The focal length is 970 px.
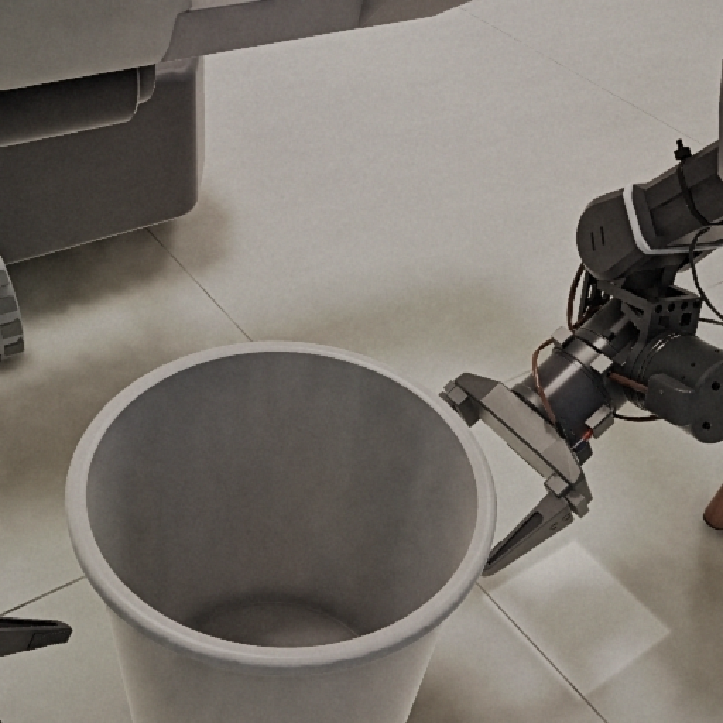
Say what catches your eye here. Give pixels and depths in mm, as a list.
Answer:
- grey trash bin (297,592): 745 mm

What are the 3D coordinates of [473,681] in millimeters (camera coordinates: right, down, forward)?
(83, 235, 713)

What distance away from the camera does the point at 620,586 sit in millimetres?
792

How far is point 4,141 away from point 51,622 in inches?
14.57

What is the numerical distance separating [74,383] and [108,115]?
27.0cm

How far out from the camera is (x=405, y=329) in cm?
101.8

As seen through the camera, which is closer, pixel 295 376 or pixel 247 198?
pixel 295 376

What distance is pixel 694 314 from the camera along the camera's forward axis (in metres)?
0.634

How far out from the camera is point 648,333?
2.037ft

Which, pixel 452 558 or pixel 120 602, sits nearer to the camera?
pixel 120 602

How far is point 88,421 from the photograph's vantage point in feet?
2.863

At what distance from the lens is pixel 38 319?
0.971 m

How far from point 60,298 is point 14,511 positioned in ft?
0.932

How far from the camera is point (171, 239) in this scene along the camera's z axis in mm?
1099

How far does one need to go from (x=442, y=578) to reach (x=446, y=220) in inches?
26.32

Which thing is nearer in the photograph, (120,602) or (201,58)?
(120,602)

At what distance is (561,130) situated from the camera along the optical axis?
4.594 ft

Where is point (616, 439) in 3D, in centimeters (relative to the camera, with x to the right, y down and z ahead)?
(24.3, 7.5, 92.3)
